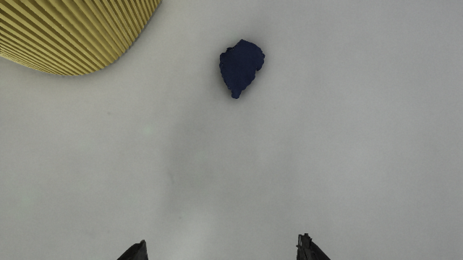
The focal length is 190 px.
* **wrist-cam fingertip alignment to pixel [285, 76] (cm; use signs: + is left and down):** -6.1, -6.5
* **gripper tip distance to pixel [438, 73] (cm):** 29.4
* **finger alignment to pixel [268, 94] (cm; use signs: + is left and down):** -4.3, -4.9
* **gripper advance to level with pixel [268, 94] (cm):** 12.6
